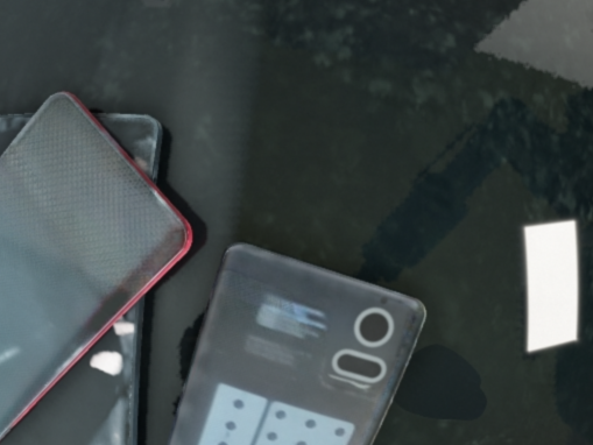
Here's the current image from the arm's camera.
[INFO] depth to the phone back cover near (348, 346): 149 mm
[INFO] the red framed phone near (16, 252) distance to camera: 131 mm
[INFO] pixel (459, 276) depth: 151 mm
[INFO] pixel (289, 323) distance from viewpoint: 148 mm
